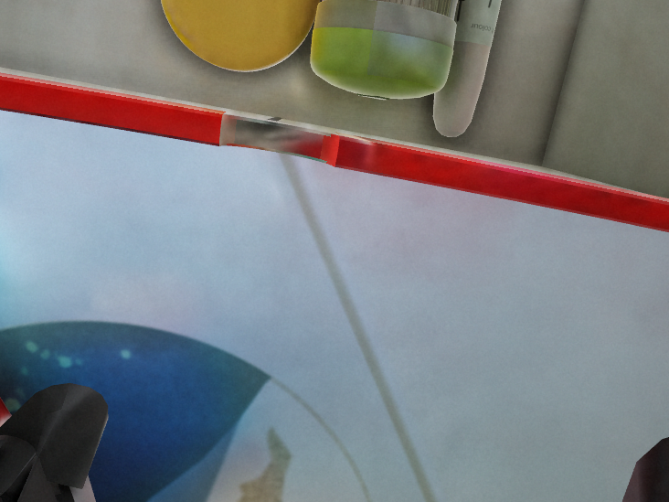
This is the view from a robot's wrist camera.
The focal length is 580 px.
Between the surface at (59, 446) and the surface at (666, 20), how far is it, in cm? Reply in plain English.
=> The segment joining the surface at (666, 20) and the surface at (59, 446) has a length of 17 centimeters.
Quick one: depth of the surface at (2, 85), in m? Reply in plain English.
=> From the lens, the surface at (2, 85) is about 0.10 meters away.
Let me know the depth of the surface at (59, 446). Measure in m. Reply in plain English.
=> The surface at (59, 446) has a depth from the camera of 0.07 meters.
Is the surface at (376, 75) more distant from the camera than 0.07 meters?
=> Yes.
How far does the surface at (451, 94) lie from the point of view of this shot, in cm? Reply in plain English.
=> Along the camera's viewing axis, the surface at (451, 94) is 19 centimeters out.
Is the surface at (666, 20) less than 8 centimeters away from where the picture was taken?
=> No.
